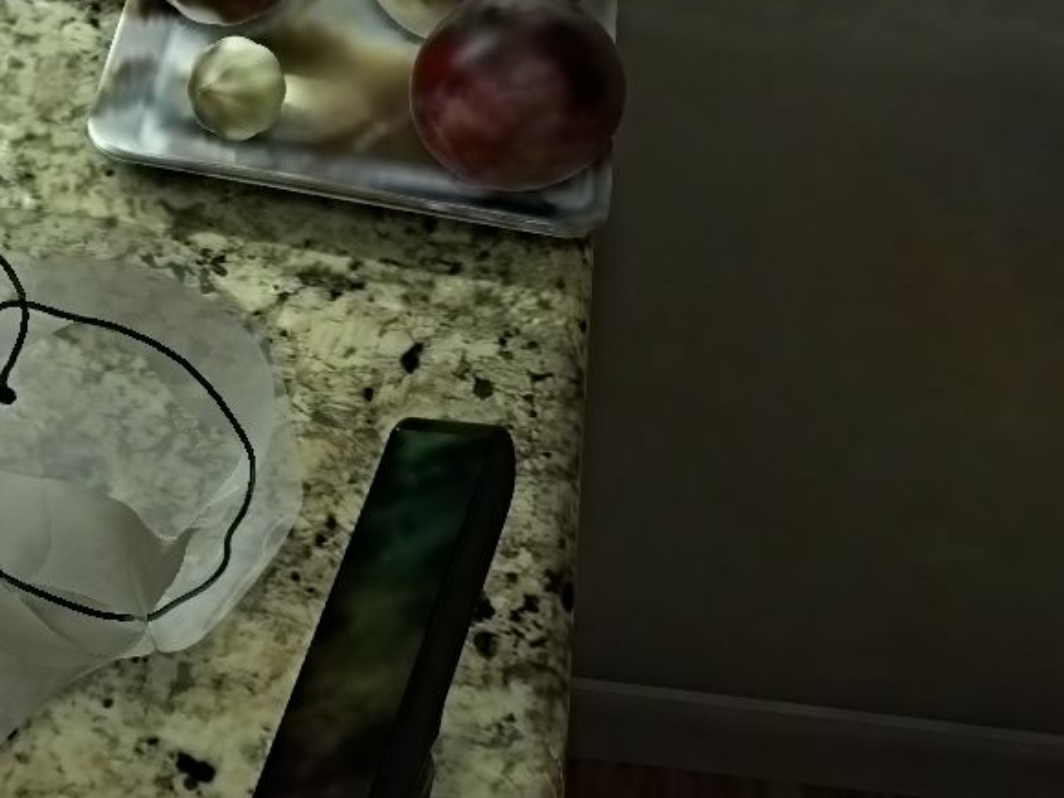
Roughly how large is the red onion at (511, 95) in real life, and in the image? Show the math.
Real size ≈ 9.8 cm
Edges: (443, 165), (591, 16)
Size in pixels = √((591 - 443)² + (165 - 16)²) = 210 px
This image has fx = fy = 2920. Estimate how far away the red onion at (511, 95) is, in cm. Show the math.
Depth = focal length × real size / size in pixels = 2920 × 9.8 / 210 = 136.3 cm
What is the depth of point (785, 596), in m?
2.11
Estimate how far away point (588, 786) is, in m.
2.23
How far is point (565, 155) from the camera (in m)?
1.36
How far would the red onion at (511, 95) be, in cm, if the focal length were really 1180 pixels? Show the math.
Depth = focal length × real size / size in pixels = 1180 × 9.8 / 210 = 55.1 cm
